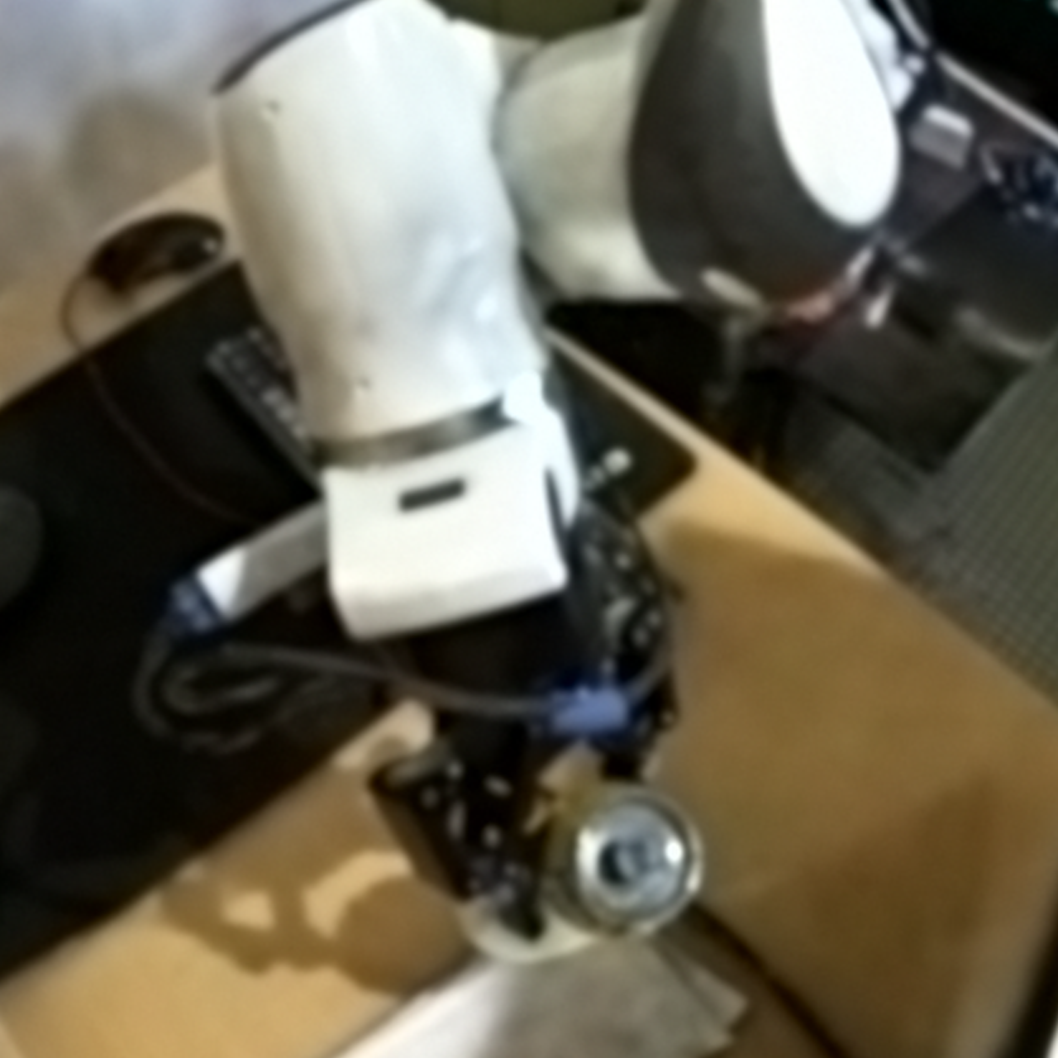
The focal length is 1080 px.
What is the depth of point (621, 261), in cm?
33.1
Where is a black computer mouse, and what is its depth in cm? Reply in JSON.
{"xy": [132, 249], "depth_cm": 84.7}
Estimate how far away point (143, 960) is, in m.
0.549
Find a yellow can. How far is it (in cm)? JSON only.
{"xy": [616, 844], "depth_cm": 39.9}
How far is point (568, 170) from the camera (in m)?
0.321
